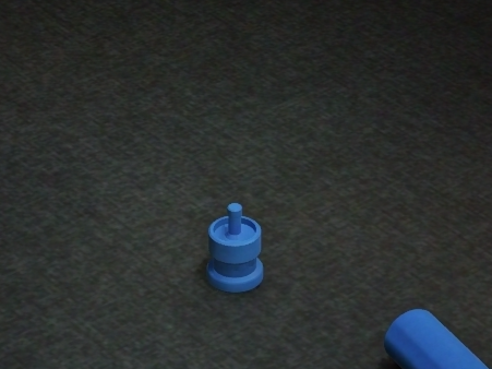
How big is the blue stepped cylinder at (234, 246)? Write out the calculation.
Real size ≈ 2.4 cm
Opposite edges: (234, 203), (234, 292)
Size in the image = 292 - 203 = 89 px
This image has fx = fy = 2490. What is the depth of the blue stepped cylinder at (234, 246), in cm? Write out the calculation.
Depth = focal length · real size / size in the image = 2490 · 2.4 / 89 = 67.1 cm
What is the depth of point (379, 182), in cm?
68.2
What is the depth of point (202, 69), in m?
0.732
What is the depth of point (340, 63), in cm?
73.3
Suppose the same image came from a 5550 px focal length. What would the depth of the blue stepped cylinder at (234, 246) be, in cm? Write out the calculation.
Depth = focal length · real size / size in the image = 5550 · 2.4 / 89 = 149.7 cm
